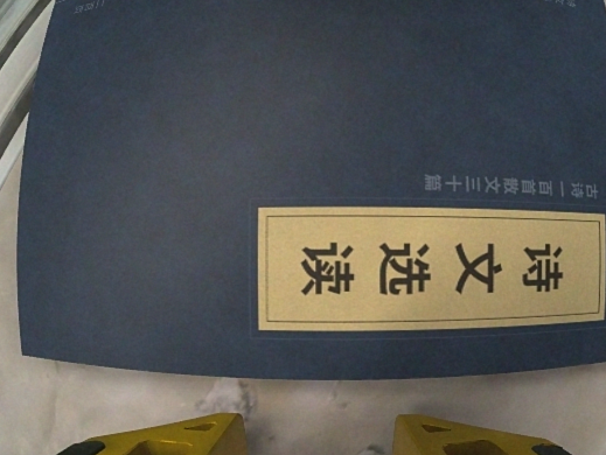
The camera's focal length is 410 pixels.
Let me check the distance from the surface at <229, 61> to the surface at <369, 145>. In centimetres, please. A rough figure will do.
4 cm.
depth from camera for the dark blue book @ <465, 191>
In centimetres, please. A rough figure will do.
9 cm.
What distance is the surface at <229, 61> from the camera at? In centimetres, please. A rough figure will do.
10 cm.
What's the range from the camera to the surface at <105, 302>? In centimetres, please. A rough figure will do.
10 cm.
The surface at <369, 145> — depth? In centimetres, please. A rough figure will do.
9 cm.
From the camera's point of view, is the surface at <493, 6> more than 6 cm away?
Yes.
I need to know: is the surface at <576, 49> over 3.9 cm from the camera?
Yes.
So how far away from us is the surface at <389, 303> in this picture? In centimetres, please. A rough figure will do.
9 cm.
